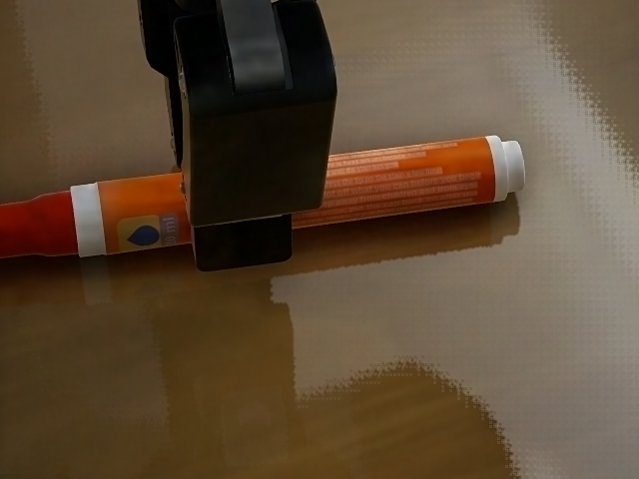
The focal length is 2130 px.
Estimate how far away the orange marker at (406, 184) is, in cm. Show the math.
Actual size ≈ 1.6 cm
Endpoints: (401, 146), (410, 212)
Apparent size = √((410 − 401)² + (212 − 146)²) = 67 px
Depth = focal length × actual size / apparent size = 2130 × 1.6 / 67 = 50.9 cm
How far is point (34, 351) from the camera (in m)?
0.480
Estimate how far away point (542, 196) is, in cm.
51.1
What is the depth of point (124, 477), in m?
0.458
